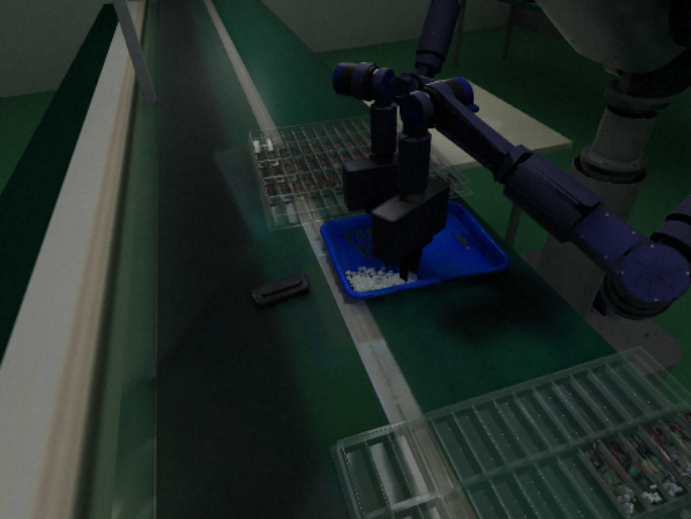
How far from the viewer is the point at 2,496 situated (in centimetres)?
56.4

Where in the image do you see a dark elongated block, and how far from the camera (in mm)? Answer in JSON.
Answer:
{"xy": [294, 285], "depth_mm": 828}

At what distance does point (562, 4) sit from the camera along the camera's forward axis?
0.774 metres

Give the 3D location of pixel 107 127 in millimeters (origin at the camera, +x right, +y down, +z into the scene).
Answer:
(-801, -443, 1478)

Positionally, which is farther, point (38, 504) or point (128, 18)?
point (128, 18)

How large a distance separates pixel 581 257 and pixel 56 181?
1410mm

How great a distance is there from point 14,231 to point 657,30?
1.332 metres

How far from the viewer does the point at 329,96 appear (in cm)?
164.4

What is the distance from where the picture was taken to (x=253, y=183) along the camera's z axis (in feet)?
3.858

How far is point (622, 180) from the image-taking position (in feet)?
3.296

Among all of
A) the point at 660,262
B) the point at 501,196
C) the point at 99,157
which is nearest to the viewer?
the point at 660,262

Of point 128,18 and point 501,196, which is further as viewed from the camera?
point 501,196

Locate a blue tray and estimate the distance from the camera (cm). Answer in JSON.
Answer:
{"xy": [468, 262], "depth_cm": 88.8}

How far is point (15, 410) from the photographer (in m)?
0.660

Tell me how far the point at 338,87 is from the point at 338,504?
639mm

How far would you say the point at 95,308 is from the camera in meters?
0.820

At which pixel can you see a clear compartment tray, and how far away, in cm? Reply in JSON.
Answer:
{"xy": [274, 206], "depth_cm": 107.0}

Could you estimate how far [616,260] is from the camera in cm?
47.2

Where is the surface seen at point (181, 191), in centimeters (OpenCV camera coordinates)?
(-43.1, -17.9, 115.4)

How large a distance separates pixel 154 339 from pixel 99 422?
0.156m
